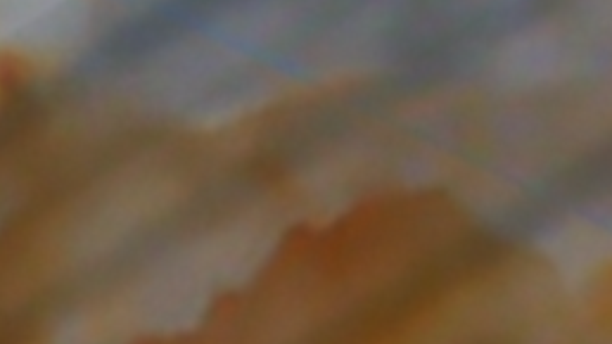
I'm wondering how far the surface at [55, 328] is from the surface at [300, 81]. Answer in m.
0.077

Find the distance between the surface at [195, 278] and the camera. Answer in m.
0.213

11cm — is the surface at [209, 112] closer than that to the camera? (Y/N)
N.

